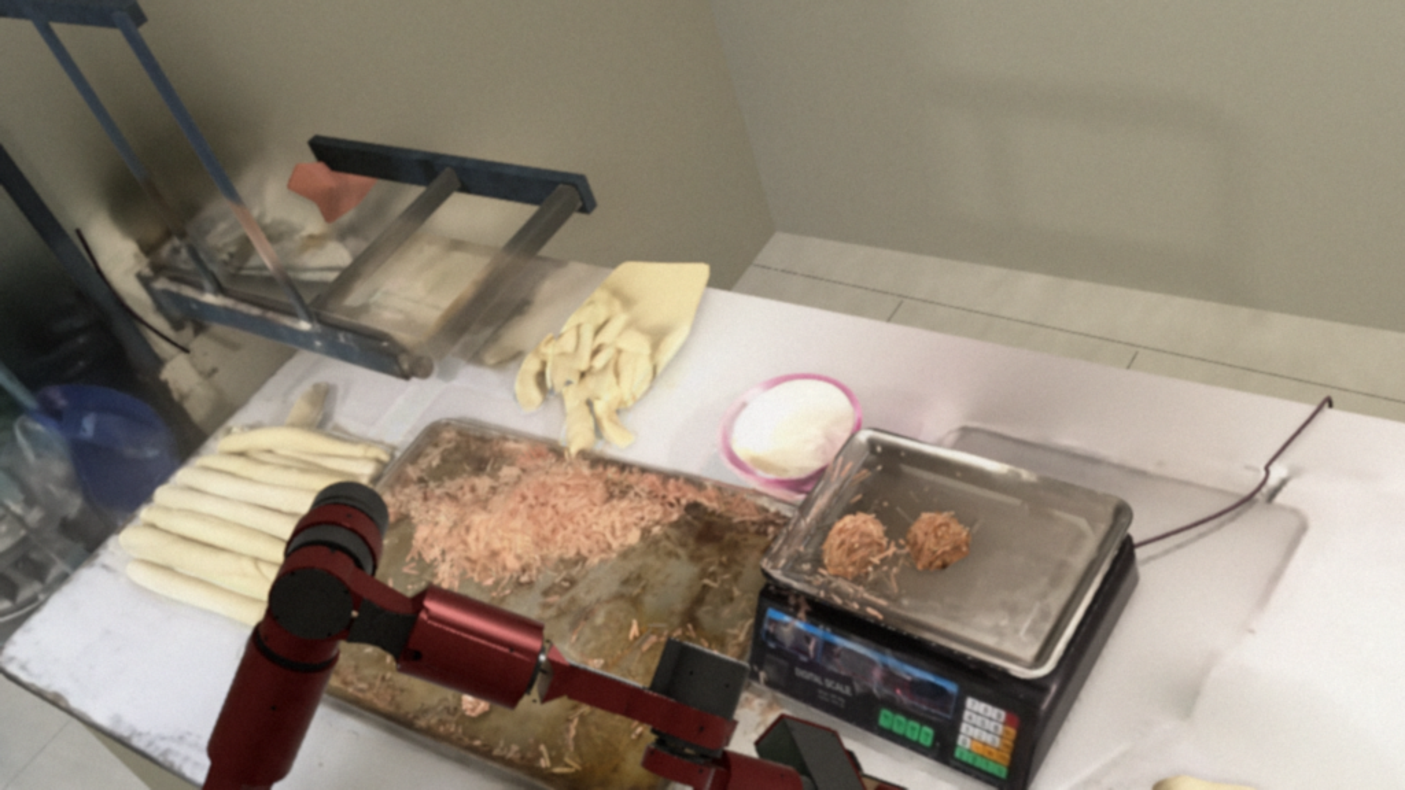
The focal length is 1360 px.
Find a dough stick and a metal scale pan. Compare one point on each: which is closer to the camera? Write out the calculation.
Dough stick: pixel (222, 568), depth: about 179.5 cm
Metal scale pan: pixel (1017, 602), depth: about 136.5 cm
Compare the depths: 136.5 < 179.5
Answer: metal scale pan
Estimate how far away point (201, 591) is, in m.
1.809
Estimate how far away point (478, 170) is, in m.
2.131
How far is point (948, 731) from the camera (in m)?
1.355
